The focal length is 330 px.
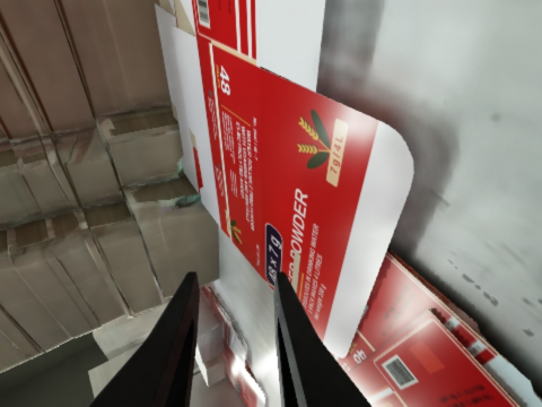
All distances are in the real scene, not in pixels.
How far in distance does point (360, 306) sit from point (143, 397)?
18.5 cm

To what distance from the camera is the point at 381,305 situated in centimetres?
21.5

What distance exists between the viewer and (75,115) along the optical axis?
15.37 inches

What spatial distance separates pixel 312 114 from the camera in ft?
0.609

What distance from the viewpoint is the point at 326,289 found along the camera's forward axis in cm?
25.4

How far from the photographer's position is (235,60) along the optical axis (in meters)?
0.224

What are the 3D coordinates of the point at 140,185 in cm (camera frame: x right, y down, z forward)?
(-18.5, -2.5, 45.0)

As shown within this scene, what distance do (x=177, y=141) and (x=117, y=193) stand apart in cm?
11.1

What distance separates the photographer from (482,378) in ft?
0.542

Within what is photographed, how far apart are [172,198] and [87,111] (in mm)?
151

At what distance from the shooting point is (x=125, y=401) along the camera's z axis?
0.216 ft

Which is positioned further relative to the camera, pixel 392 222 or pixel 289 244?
pixel 289 244

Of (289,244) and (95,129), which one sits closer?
(289,244)

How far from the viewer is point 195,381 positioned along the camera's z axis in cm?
82.4

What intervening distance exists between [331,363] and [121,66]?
0.420 metres

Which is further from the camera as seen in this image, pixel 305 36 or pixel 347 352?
pixel 347 352

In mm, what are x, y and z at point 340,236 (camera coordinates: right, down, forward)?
(44, 21, 213)

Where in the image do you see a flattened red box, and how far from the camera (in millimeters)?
[405,296], 193 millimeters
